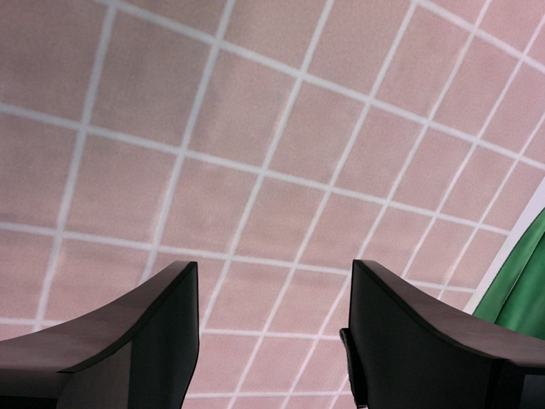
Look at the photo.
[INFO] point (x=517, y=234) L/R of the gripper: right
[INFO] gripper advance to level with point (x=522, y=293) (m): 0.187
[INFO] point (x=522, y=293) left/right of gripper: right
[INFO] end effector aim correction toward point (x=251, y=27) (m; use signs: + is right and up): [-0.010, 0.074]
[INFO] point (x=517, y=234) camera range (m): 0.308
